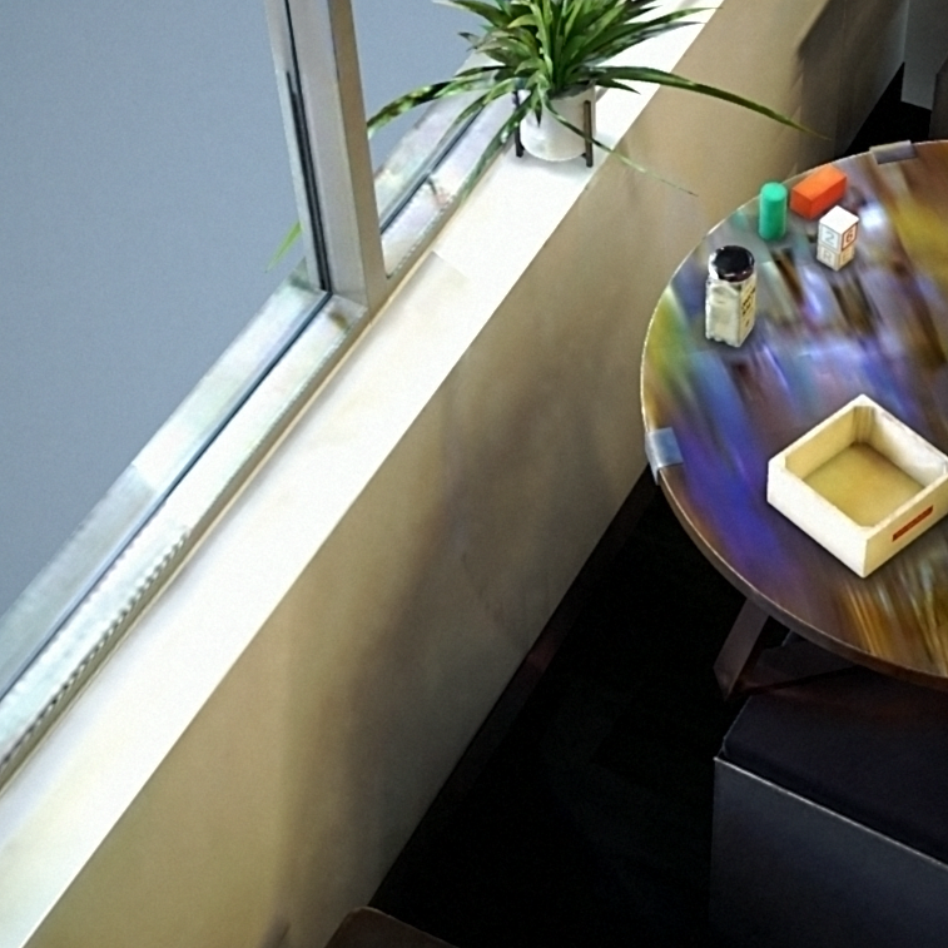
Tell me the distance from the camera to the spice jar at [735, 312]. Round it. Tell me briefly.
Depth: 2.3 m.
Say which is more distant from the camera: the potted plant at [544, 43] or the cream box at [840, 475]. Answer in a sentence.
I think the potted plant.
